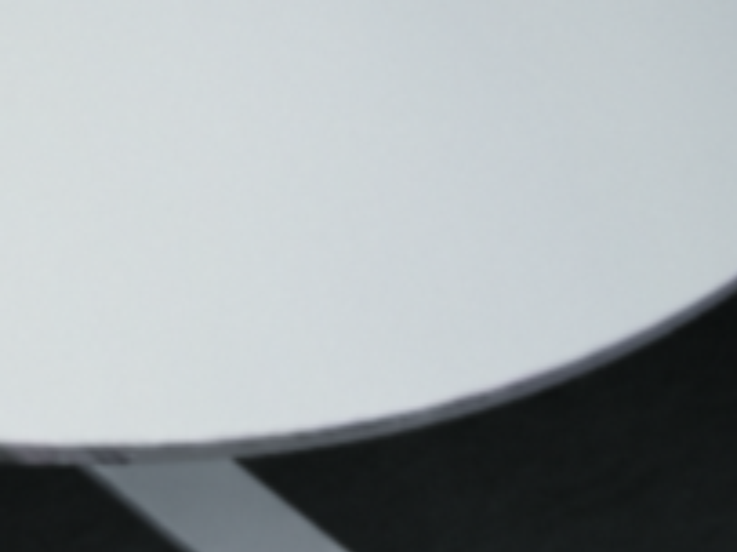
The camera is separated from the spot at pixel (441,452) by 1708 mm.
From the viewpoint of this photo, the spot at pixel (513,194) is 922 mm away.
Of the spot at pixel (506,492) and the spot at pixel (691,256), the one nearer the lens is the spot at pixel (691,256).
